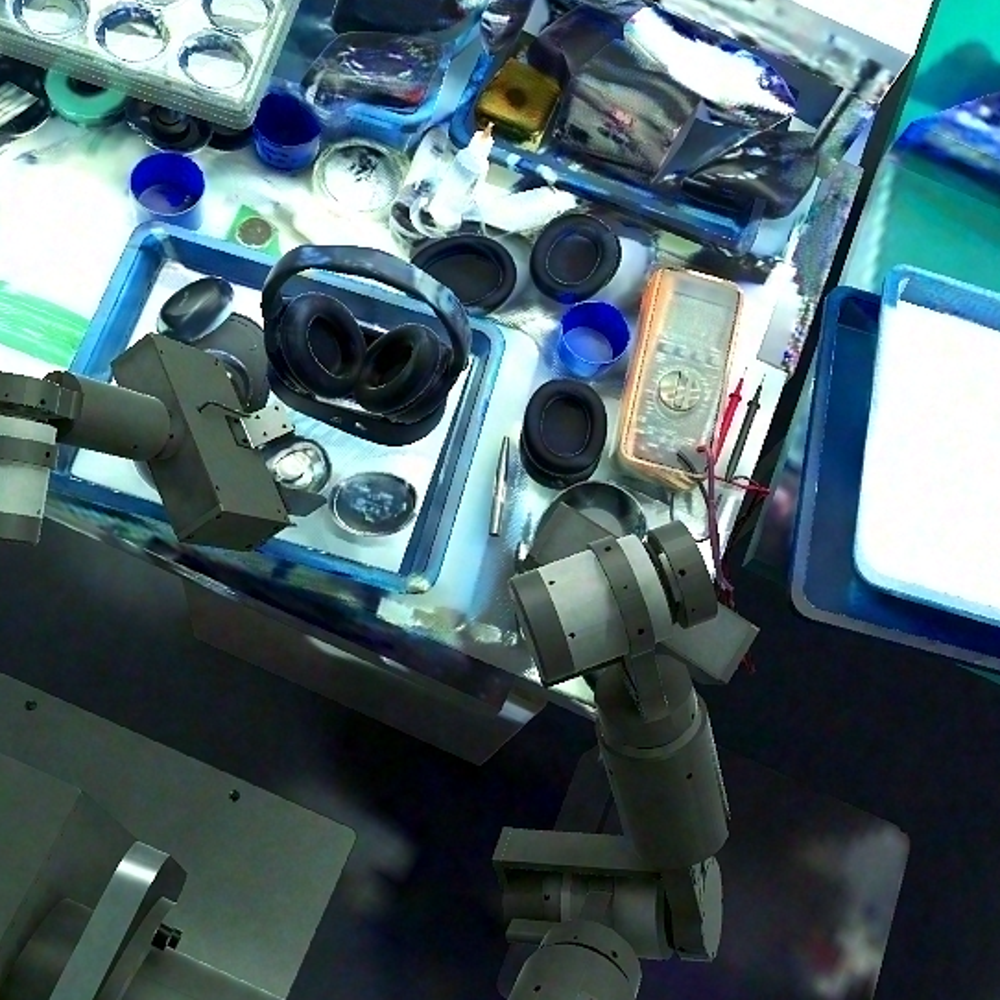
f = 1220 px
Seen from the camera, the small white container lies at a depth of one hundred eighteen centimetres.
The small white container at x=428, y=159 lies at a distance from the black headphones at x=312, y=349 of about twenty-seven centimetres.
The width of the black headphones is seventeen centimetres.
